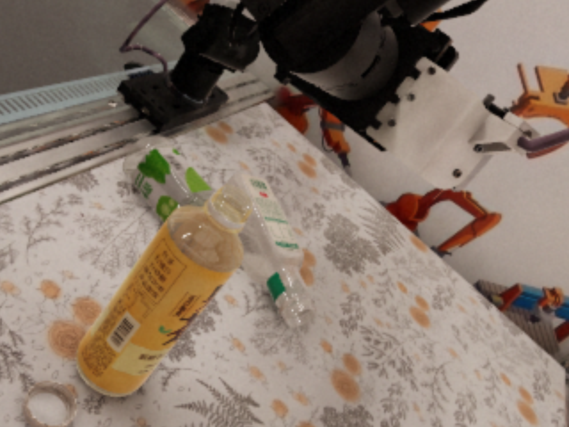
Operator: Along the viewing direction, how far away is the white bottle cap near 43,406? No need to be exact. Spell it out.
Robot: Forty-seven centimetres
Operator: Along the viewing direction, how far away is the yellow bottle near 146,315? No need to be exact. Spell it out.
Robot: Forty-six centimetres
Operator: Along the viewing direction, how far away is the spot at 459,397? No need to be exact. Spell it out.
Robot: Eighty-five centimetres
